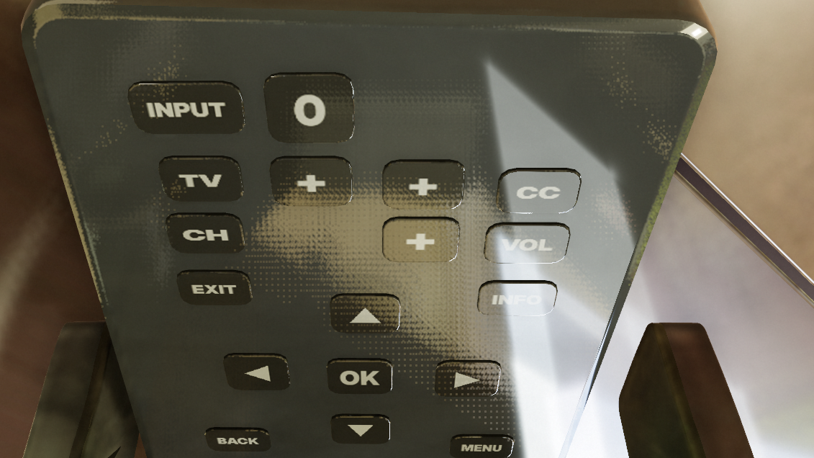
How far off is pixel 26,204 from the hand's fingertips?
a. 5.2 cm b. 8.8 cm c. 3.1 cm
a

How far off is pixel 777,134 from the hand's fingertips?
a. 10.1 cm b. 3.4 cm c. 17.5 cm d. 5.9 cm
d

